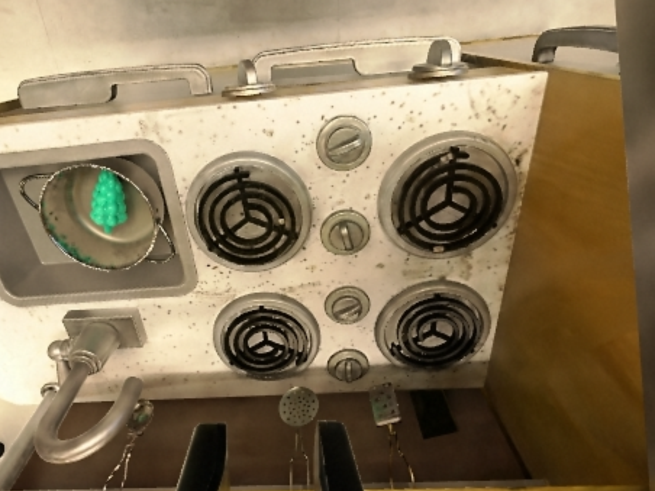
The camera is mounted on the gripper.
**Question:** Is it the case that the point at column 418, row 332 lies farther from the camera than the tap spout at pixel column 81, row 443? Yes or no?
**Answer:** yes

**Question:** Is it the case that the point at column 612, row 87 lies farther from the camera than the metal utensil at pixel column 303, row 401? Yes or no?
**Answer:** no

**Question:** Is it the case that the point at column 345, row 97 lies farther from the camera than the point at column 435, row 287? Yes or no?
**Answer:** no

**Question:** Is it the case that the point at column 258, row 42 lies farther from the camera than the point at column 115, row 287? Yes or no?
**Answer:** yes

**Question:** What's the depth of the faucet at pixel column 103, row 339 in this frame? Report lengths in centimeters. A rough figure will do. Use a full sentence.
**Answer:** The range from the camera to the faucet at pixel column 103, row 339 is 45 centimeters.

